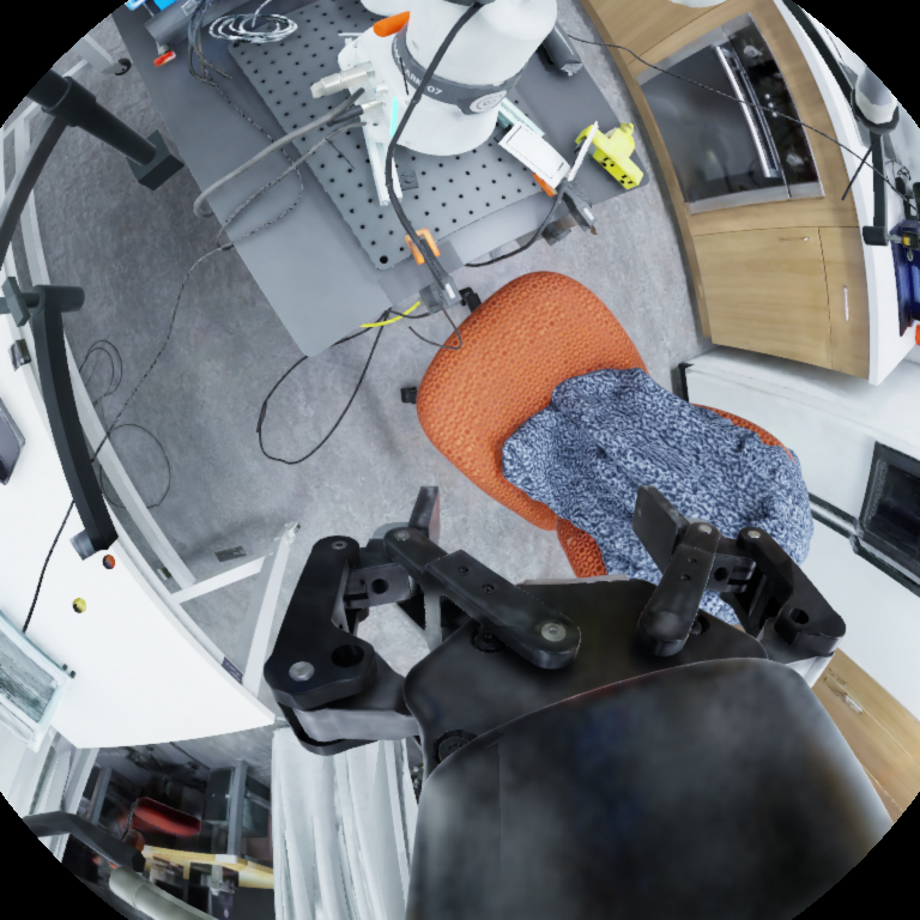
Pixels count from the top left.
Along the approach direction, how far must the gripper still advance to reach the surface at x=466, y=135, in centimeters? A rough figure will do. approx. 27 cm
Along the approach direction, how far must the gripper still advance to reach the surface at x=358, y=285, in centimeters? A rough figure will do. approx. 33 cm
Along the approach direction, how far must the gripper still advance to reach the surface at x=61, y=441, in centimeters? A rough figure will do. approx. 2 cm
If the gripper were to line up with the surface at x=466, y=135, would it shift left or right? left
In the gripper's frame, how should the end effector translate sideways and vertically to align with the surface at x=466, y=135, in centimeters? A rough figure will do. 3 cm left, 29 cm up
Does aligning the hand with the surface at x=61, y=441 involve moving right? no
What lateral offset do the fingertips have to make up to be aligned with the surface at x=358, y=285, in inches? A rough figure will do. 7 in left
